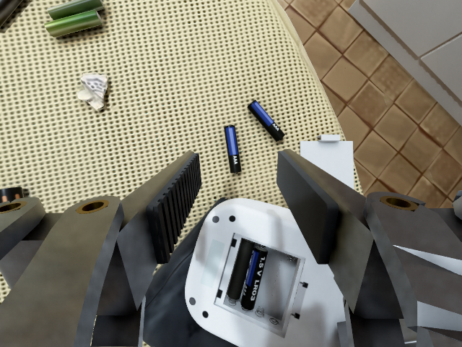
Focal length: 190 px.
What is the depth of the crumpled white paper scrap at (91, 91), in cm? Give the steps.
Physical span ≈ 2.8 cm
Edges: (89, 103), (95, 72)
Span in the image = √((95 - 89)² + (103 - 72)²) = 32 px
Depth = focal length × physical span / span in the image = 190 × 2.8 / 32 = 16.6 cm
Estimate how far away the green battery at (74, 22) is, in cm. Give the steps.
Physical span ≈ 4.5 cm
Edges: (46, 31), (99, 16)
Span in the image = √((99 - 46)² + (31 - 16)²) = 55 px
Depth = focal length × physical span / span in the image = 190 × 4.5 / 55 = 15.5 cm
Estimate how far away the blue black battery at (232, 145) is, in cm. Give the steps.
Physical span ≈ 4.4 cm
Edges: (229, 125), (236, 173)
Span in the image = √((236 - 229)² + (173 - 125)²) = 49 px
Depth = focal length × physical span / span in the image = 190 × 4.4 / 49 = 17.1 cm
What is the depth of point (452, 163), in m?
1.111
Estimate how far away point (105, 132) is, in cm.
17.1
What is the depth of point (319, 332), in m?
0.122
